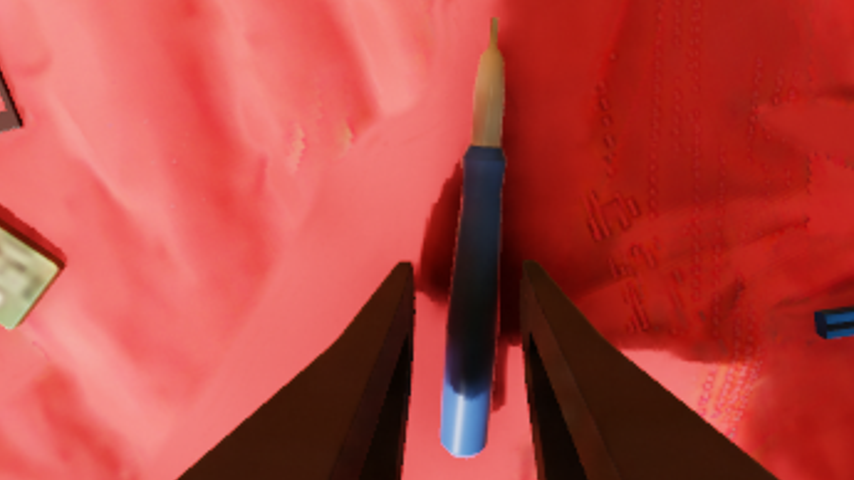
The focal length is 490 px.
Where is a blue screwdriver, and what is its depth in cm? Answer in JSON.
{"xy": [488, 100], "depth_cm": 10.3}
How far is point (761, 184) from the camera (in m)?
0.116
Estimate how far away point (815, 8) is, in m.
0.114
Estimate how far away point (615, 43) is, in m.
0.115
